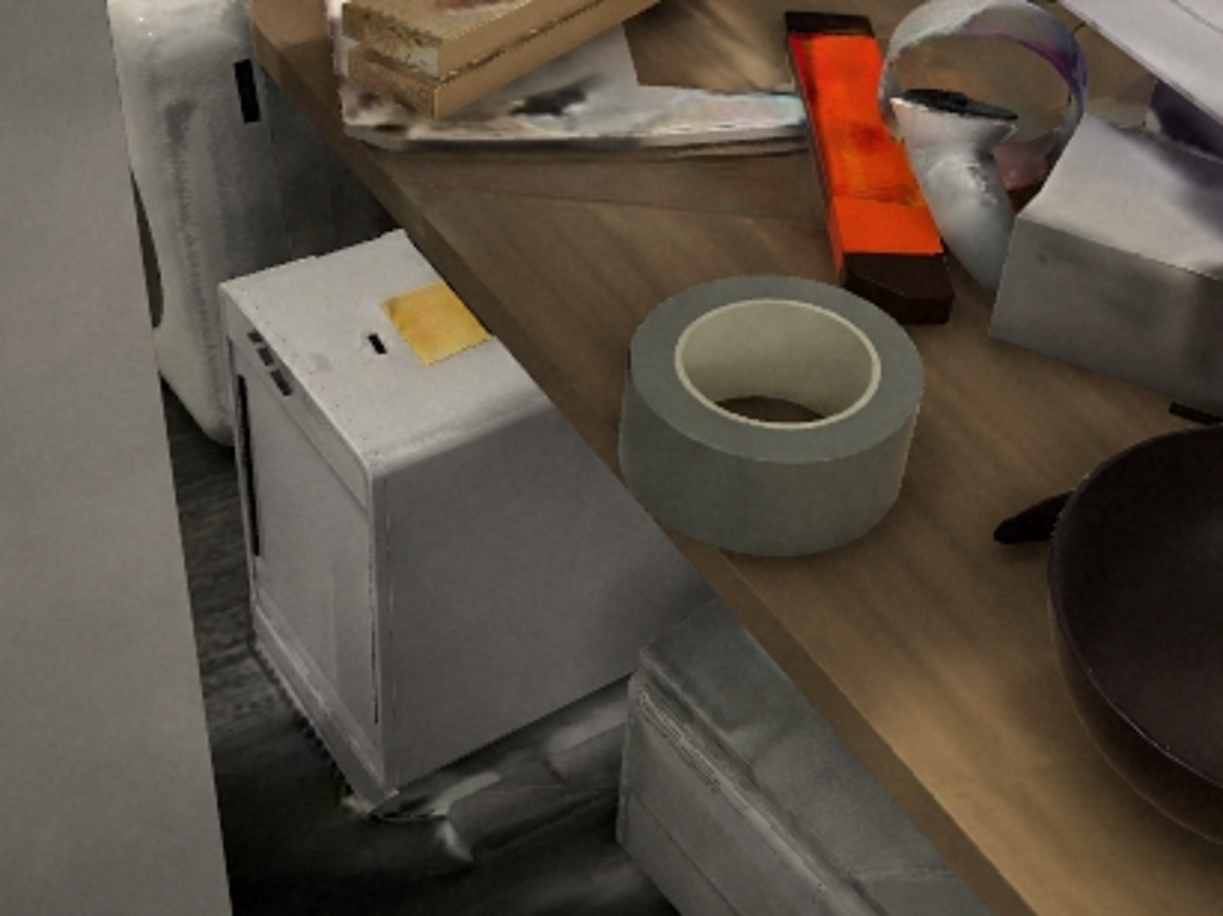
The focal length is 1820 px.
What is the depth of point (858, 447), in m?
0.638
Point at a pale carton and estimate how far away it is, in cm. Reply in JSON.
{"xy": [1114, 251], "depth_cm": 72.7}
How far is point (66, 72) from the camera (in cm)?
46.2
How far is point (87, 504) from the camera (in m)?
0.551
